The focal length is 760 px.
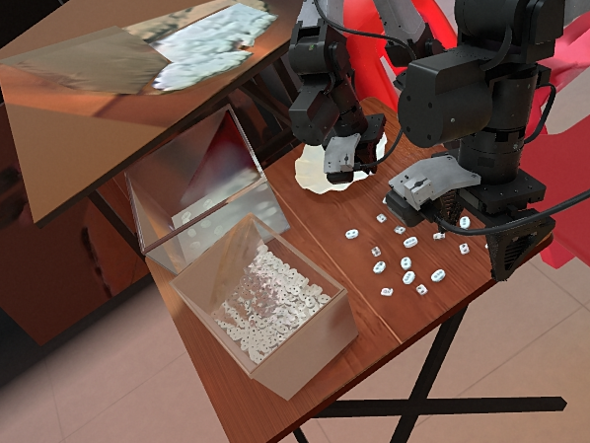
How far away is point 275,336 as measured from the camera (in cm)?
122.8

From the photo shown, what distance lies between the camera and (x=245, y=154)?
1595 mm

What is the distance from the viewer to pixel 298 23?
3.896 feet

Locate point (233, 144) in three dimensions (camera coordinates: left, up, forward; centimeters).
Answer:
(12.9, 16.0, 158.0)

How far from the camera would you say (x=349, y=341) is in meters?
1.179

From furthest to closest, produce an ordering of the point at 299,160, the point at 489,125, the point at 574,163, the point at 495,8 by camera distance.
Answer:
1. the point at 299,160
2. the point at 574,163
3. the point at 489,125
4. the point at 495,8

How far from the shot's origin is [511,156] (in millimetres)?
709

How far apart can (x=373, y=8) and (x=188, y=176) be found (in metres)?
0.729

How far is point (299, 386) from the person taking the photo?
1155 millimetres

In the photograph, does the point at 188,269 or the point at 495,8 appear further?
the point at 188,269

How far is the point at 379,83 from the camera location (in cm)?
202.2

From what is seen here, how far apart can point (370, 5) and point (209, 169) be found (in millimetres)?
707

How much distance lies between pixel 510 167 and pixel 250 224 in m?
0.677

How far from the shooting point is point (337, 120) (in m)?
1.244

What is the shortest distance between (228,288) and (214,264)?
0.186ft

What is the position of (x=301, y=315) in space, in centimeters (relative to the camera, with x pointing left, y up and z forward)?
(-1.0, -14.7, 119.6)

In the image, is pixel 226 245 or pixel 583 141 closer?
pixel 226 245

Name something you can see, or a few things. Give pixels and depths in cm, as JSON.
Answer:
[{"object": "translucent plastic bin", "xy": [296, 367], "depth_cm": 112.9}]
